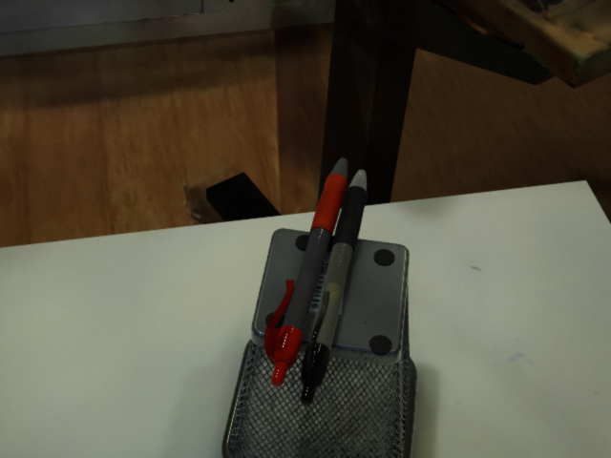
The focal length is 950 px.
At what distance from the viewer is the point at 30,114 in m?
1.79

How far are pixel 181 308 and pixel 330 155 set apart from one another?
1.866ft

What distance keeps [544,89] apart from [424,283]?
1.41 meters

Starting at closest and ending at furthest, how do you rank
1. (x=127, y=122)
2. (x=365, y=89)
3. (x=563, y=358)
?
(x=563, y=358)
(x=365, y=89)
(x=127, y=122)

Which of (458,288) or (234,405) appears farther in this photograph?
(458,288)

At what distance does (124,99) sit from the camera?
5.999ft

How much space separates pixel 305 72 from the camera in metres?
1.91

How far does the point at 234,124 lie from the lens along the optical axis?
1.79 metres

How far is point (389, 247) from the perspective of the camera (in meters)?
0.47

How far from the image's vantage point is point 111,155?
67.83 inches

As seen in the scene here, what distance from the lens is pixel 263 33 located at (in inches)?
78.37

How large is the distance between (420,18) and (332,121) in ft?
0.77

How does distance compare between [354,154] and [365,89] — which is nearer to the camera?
[365,89]

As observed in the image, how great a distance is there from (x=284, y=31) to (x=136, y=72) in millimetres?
329

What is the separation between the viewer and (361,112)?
102.0cm

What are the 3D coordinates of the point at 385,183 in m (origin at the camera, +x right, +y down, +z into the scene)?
(0.093, -0.053, 1.107)

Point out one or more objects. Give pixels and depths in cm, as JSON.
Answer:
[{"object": "tipped mesh bin", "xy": [379, 296], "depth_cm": 44.6}, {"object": "red grey pen", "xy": [295, 320], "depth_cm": 42.0}]

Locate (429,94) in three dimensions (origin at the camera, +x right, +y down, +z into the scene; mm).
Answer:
(244, -264, 1878)
